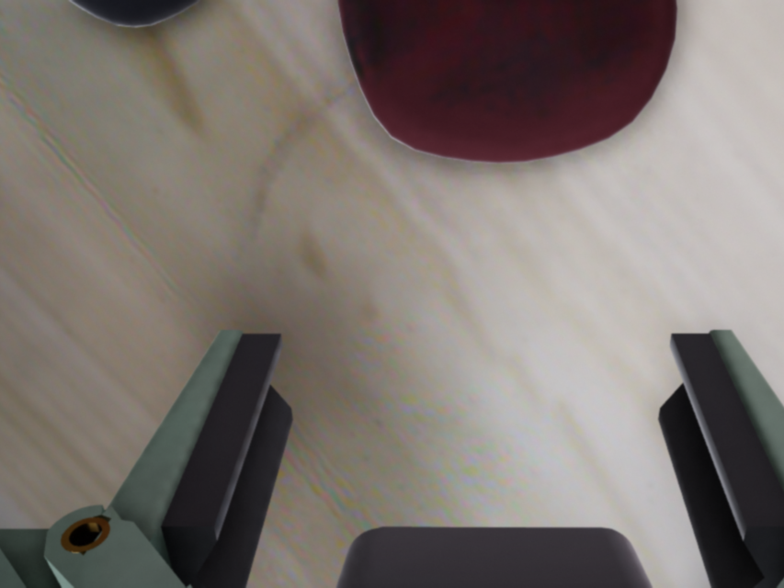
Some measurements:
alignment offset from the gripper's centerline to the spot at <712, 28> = Right by 6 cm, then up by 5 cm.
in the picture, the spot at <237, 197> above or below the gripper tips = Above.
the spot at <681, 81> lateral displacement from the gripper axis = Right by 5 cm.
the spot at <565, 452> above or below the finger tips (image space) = Below.
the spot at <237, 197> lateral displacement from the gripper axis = Left by 6 cm.
